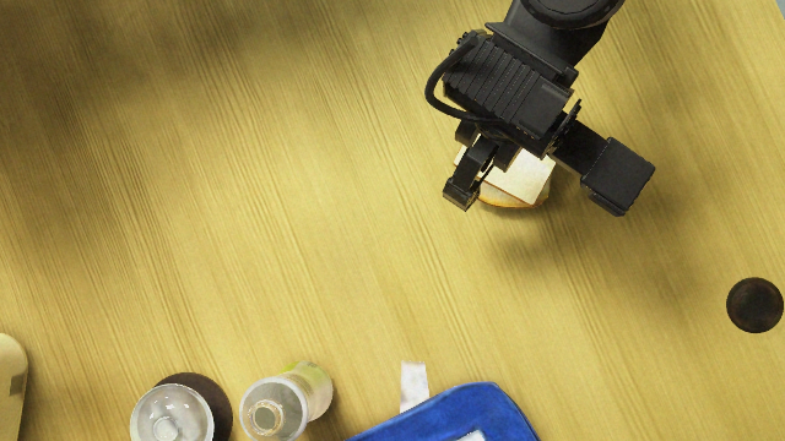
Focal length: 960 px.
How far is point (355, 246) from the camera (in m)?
1.040
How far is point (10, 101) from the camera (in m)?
1.077
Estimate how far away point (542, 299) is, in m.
1.022
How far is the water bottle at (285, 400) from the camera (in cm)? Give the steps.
Actual span ≈ 5.6 cm
Edge pixels: (272, 377), (302, 432)
Span in pixels = sqrt((302 - 272)^2 + (432 - 377)^2) = 63 px
Depth = focal length * actual span / span in pixels = 960 * 5.6 / 63 = 85.3 cm
